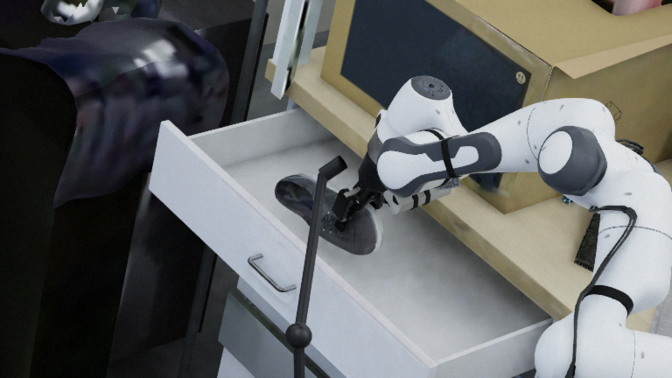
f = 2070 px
**Question:** Say the depth of the spot at pixel x=179, y=352.
**Answer:** 4.67 m

**Question:** Can you estimate how far the spot at pixel x=636, y=29 is from the spot at pixel x=179, y=352?
**Answer:** 1.47 m

**Question:** Which of the spot at pixel x=534, y=143 or the spot at pixel x=281, y=212 is the shorter distance from the camera?
**Answer:** The spot at pixel x=534, y=143

**Question:** Q: distance between the spot at pixel x=524, y=47 and the spot at pixel x=16, y=233?
**Answer:** 1.14 m

**Question:** Measure how far the spot at pixel x=667, y=150 and the spot at pixel x=534, y=143 are from each other.
**Answer:** 0.82 m

**Question:** How far does the spot at pixel x=667, y=150 lie from the point of view of this shot?
**Answer:** 3.97 m

